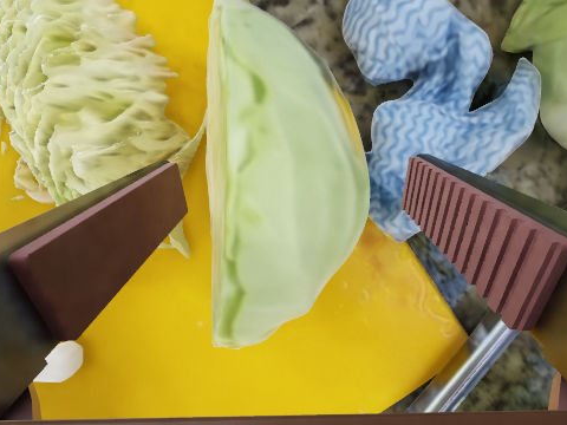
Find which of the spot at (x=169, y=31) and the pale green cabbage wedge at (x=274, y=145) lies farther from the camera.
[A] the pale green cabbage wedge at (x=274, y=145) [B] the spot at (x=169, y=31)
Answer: [B] the spot at (x=169, y=31)
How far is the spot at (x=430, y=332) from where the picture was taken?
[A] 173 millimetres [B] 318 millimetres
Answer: [A] 173 millimetres
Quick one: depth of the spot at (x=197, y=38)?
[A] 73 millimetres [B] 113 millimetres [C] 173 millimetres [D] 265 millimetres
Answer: [C] 173 millimetres
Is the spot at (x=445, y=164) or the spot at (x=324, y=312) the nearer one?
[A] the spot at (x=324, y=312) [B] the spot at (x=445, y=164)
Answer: [B] the spot at (x=445, y=164)
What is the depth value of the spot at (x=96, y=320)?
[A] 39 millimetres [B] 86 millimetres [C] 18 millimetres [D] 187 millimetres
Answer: [D] 187 millimetres
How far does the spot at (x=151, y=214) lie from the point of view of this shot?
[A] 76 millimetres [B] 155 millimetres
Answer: [A] 76 millimetres
